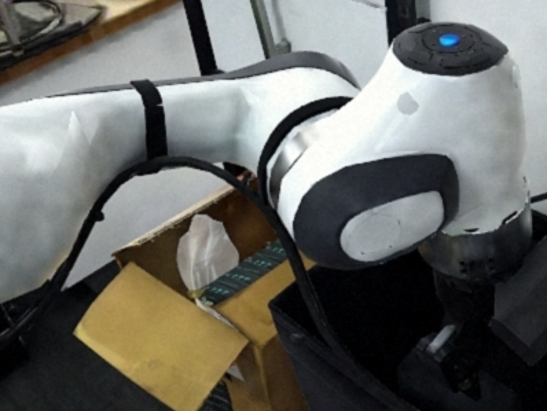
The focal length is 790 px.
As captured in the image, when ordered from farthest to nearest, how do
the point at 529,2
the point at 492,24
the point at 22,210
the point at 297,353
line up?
1. the point at 297,353
2. the point at 492,24
3. the point at 529,2
4. the point at 22,210

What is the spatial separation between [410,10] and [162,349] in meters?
0.46

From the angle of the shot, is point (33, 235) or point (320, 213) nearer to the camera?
point (33, 235)

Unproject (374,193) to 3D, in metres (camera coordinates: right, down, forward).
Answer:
(0.061, -0.007, 0.477)

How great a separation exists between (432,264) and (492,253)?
50 mm

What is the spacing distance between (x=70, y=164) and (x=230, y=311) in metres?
0.46

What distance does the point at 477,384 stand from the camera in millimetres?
682

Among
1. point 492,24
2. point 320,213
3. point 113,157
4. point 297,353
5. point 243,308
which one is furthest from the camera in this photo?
point 243,308

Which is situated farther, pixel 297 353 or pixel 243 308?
pixel 243 308

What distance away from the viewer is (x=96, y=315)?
3.181ft

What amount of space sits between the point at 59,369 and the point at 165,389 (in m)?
1.70

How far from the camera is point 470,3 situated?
0.69m

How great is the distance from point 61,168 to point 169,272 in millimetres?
650

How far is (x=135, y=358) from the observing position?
91.0 centimetres

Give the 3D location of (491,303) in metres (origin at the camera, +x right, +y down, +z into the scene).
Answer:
(0.168, 0.075, 0.600)

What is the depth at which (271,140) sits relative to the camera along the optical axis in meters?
0.53

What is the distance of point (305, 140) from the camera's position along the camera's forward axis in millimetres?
506

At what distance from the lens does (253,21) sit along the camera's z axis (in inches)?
38.31

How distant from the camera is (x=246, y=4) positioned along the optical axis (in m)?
0.97

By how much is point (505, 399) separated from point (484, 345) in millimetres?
249

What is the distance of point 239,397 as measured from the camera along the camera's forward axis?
990 millimetres

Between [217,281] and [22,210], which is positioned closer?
[22,210]

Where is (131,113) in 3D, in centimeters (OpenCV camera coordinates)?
(-9.2, -6.0, 52.9)
